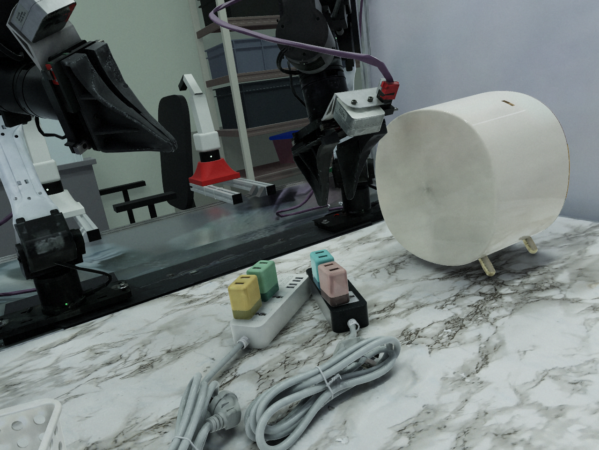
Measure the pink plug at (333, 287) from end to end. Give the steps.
Real span: about 5.9 cm
Opposite edges: (331, 261), (336, 306)
Span in pixels = sqrt((336 - 331)^2 + (306 - 261)^2) = 45 px
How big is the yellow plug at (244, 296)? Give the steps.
Real span: about 6.1 cm
Opposite edges: (241, 274), (249, 319)
Span in pixels = sqrt((249 - 241)^2 + (319 - 274)^2) = 46 px
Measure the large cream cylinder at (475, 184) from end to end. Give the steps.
Real span: about 22.0 cm
Opposite edges: (454, 99), (493, 252)
Span in pixels = sqrt((493 - 454)^2 + (252 - 99)^2) = 158 px
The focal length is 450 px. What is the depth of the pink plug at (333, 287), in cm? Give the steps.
Distance = focal length * real span / span in pixels = 450 * 5.9 / 45 = 59.0 cm
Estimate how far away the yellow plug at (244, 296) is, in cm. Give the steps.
Distance = focal length * real span / span in pixels = 450 * 6.1 / 46 = 59.7 cm
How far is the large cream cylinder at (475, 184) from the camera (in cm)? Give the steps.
Distance = focal length * real span / span in pixels = 450 * 22.0 / 158 = 62.7 cm
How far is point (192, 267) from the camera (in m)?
0.87
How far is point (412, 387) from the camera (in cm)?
45.1
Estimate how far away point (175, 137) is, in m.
2.21
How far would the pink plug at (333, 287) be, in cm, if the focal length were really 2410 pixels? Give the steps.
Distance = focal length * real span / span in pixels = 2410 * 5.9 / 45 = 316.0 cm
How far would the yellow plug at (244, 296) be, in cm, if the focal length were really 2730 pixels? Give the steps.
Distance = focal length * real span / span in pixels = 2730 * 6.1 / 46 = 362.0 cm
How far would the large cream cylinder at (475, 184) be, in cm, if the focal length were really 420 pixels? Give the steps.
Distance = focal length * real span / span in pixels = 420 * 22.0 / 158 = 58.5 cm
